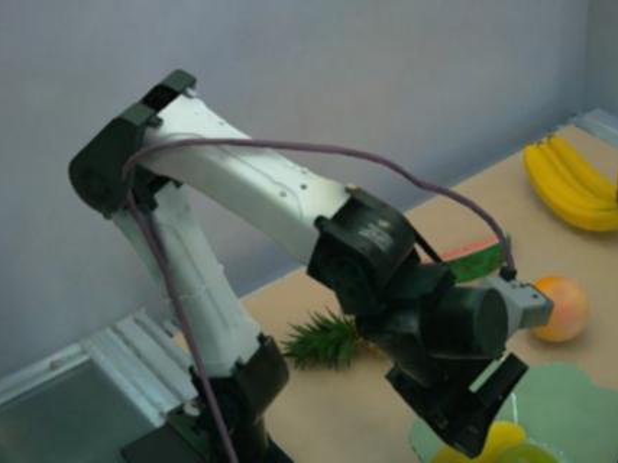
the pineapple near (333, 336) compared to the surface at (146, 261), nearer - The surface at (146, 261).
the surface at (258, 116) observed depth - 4.7 feet.
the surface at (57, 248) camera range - 4.4 feet.
